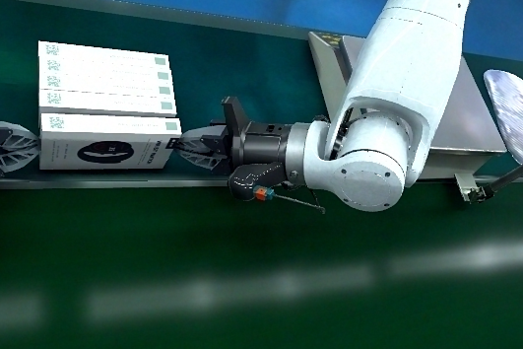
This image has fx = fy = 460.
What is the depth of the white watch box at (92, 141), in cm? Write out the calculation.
True size ≈ 16.3 cm
Opposite edges: (40, 141), (178, 141)
Apparent size = 178 - 40 = 138 px
Depth = focal length * true size / apparent size = 460 * 16.3 / 138 = 54.3 cm
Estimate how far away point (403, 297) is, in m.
0.74
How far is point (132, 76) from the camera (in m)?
0.60
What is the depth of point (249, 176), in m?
0.53
